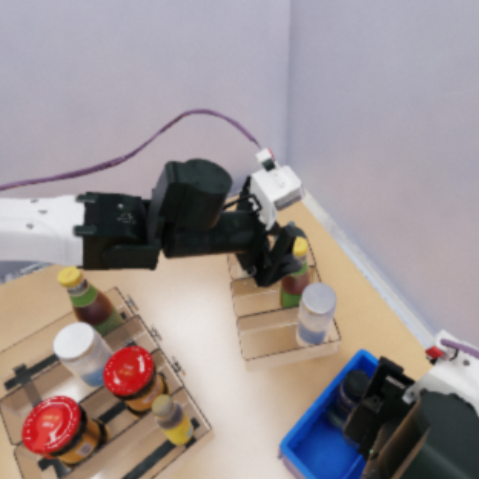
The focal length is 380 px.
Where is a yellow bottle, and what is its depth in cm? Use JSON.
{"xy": [183, 427], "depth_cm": 53.7}
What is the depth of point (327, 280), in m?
0.798
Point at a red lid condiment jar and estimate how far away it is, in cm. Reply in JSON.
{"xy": [95, 435], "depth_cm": 54.4}
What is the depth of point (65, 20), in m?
0.594
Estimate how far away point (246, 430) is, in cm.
60.5
